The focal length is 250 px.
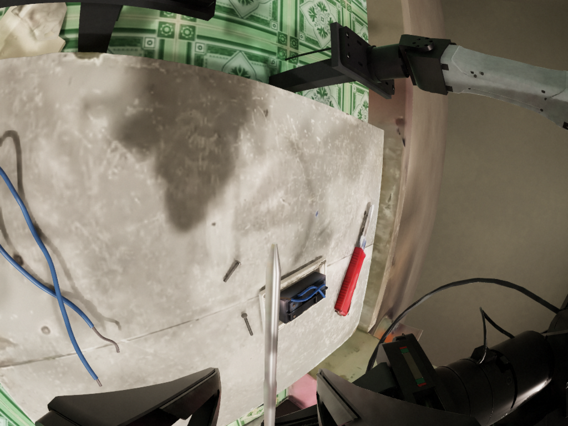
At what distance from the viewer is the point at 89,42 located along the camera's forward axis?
178 mm

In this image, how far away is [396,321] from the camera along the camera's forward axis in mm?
249

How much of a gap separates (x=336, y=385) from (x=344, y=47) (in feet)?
1.26

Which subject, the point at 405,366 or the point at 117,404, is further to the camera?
the point at 405,366

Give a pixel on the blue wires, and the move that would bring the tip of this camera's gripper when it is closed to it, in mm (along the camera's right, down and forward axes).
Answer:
(41,246), offset (-155, -57, 11)

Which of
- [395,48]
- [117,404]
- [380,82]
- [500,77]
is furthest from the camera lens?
[380,82]

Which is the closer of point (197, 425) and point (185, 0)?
point (197, 425)

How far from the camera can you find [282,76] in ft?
1.62

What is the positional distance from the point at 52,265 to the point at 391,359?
224 millimetres

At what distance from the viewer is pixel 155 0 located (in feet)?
0.42

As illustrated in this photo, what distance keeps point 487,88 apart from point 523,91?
5.4 centimetres

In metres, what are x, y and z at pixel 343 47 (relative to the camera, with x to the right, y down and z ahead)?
(0.087, -0.243, 0.296)

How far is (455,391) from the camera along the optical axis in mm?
86

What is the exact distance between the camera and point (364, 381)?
109mm

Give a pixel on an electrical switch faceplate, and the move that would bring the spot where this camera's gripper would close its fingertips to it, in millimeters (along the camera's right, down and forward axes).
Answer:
(310, 278), offset (42, 6, 219)

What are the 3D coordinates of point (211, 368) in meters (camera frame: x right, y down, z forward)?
(-0.033, 0.071, 0.093)

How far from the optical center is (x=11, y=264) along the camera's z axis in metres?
0.09

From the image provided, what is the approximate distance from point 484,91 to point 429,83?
9.0 centimetres

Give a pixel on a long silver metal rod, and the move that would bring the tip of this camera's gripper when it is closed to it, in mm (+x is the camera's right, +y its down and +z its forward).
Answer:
(271, 381), offset (2, -10, -10)

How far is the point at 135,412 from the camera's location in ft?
0.12

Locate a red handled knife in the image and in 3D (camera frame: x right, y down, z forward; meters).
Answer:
(343, 310), at (0.102, 0.169, 0.395)
